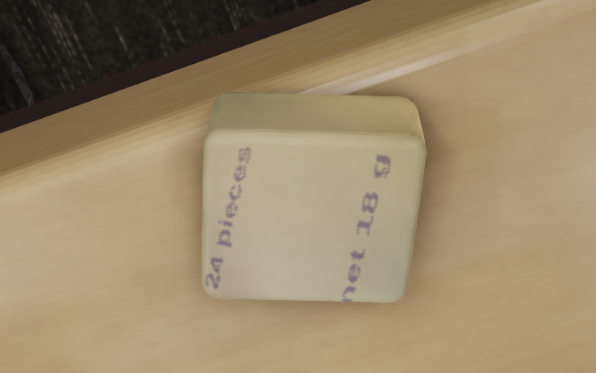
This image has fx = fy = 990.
Query: Distance of pixel (266, 243) relative to the small pale box at (296, 165)? (in cm) Number only.
Result: 1.9
Query: Judging by depth only, is the small pale box at (296, 165) nearer to the viewer than pixel (159, 0)? Return a boolean.
Result: True
Query: How far is pixel (159, 0) to pixel (73, 345)? (in cm) Number only.
Result: 105.3
Query: Compute the depth of pixel (313, 23) in camera coordinates. (in cm) Number only.
Result: 23.6
Query: I need the depth offset of pixel (37, 13) relative to pixel (57, 239), please. (in cm) Number only.
Result: 103.8
Query: Distance of pixel (266, 243) from the lens? (in cm) Number only.
Result: 20.0
Query: Distance of pixel (73, 345) from the lens? (in cm) Number only.
Result: 24.0
Query: Find the depth of pixel (211, 282). (in cm) Number only.
Result: 20.5
